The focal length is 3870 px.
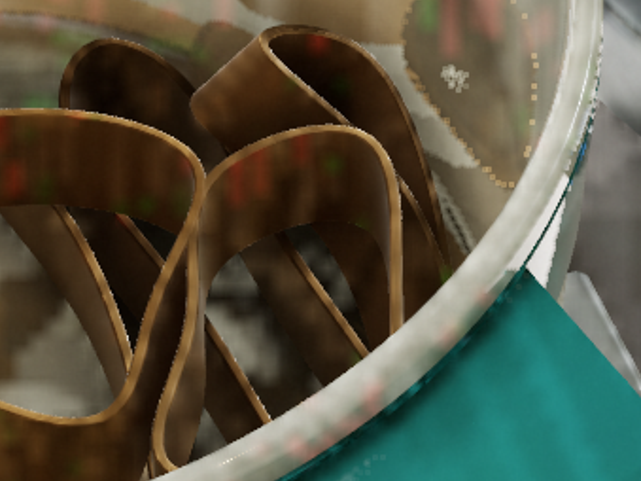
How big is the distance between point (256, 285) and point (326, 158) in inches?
0.87

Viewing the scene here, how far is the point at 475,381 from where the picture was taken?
0.277 metres

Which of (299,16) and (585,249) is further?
(585,249)

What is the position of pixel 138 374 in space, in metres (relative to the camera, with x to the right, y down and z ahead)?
(-0.015, 0.011, 0.319)

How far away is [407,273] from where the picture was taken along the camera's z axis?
0.348m

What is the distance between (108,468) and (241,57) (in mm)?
46

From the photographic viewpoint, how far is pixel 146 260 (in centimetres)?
34.5

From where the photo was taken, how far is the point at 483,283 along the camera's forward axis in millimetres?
278

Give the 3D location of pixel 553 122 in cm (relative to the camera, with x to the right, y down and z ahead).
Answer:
(1.7, -0.9, 29.0)

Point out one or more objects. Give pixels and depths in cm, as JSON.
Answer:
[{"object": "rubber band", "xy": [307, 190], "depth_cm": 34.4}]

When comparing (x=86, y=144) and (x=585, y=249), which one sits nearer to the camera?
(x=86, y=144)

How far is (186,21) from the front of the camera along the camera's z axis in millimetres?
374

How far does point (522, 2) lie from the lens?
323 mm

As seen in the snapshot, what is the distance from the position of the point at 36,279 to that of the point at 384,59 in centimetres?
3.8

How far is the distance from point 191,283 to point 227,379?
0.044 feet

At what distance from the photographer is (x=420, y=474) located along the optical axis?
271mm

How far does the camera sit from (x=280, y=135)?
1.110 feet
